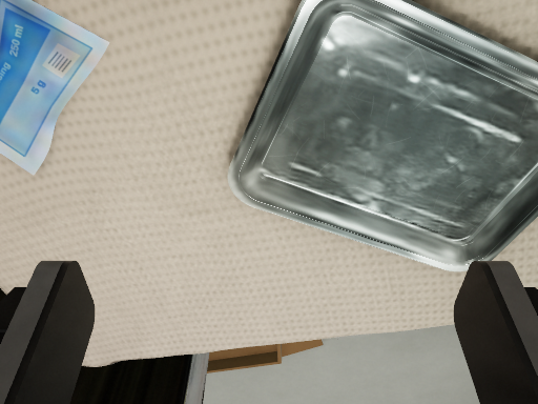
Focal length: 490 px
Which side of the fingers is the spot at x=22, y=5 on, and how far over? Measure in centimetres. 17.0 cm to the left
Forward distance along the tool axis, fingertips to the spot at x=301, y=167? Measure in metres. about 0.250 m
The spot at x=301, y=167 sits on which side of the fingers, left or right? right
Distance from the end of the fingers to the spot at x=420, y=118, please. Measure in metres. about 0.296 m
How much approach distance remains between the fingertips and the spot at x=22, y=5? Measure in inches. about 10.5 in
